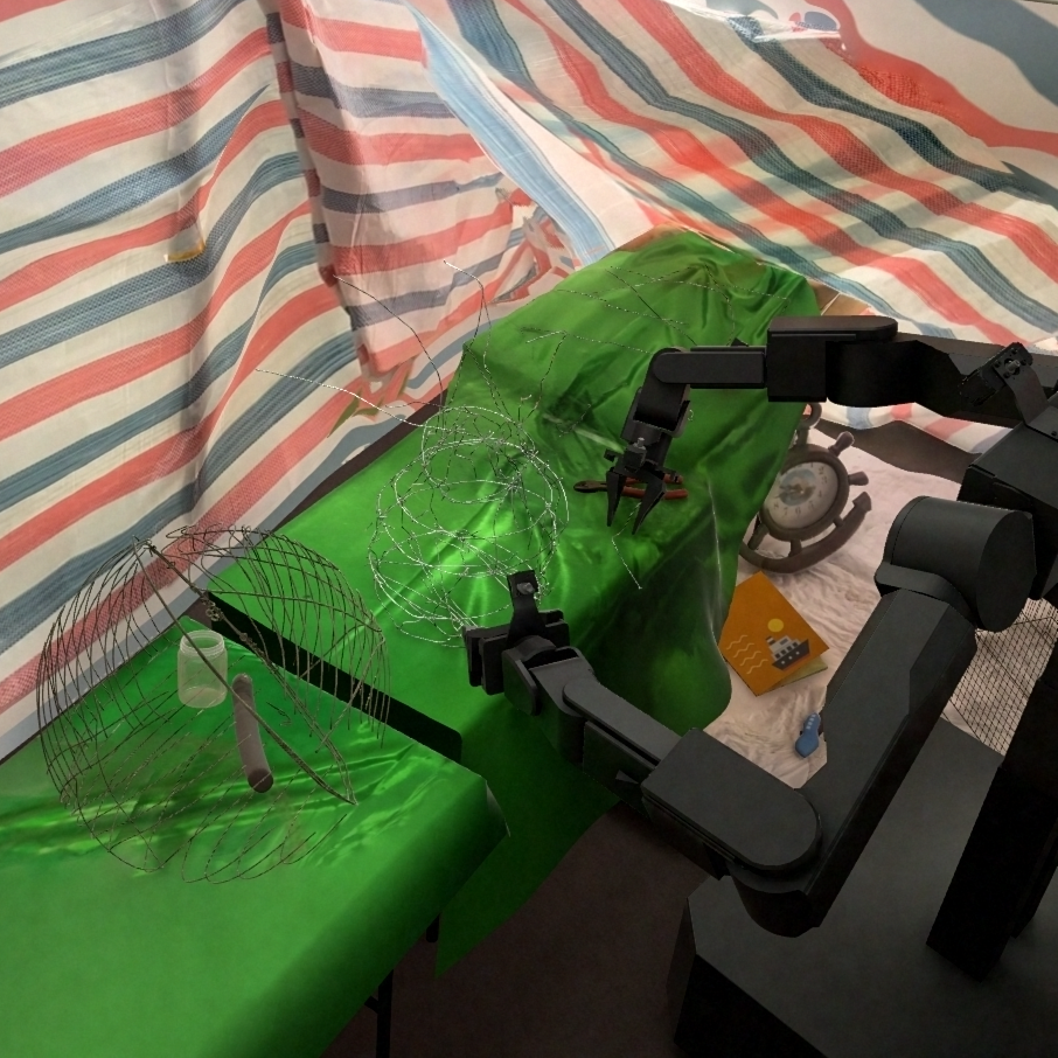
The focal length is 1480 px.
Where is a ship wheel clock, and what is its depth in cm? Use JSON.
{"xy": [801, 494], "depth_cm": 274.5}
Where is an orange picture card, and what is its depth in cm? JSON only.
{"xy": [759, 615], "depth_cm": 262.5}
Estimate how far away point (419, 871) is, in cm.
160.7
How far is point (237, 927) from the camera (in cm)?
152.2
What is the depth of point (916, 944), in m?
1.935
